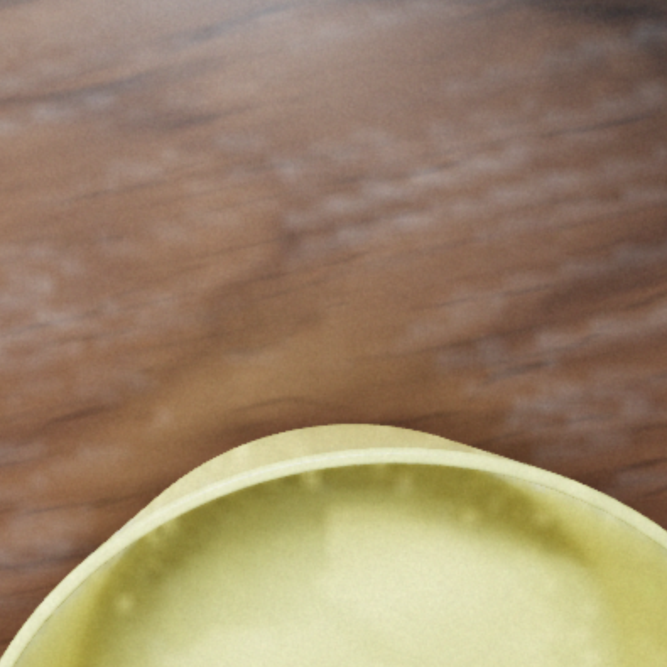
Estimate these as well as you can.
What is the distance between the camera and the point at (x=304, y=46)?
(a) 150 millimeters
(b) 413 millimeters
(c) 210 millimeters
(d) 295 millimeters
(a)
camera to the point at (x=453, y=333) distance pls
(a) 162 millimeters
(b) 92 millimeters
(a)
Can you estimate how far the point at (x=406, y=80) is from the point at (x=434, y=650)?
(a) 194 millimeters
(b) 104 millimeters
(b)
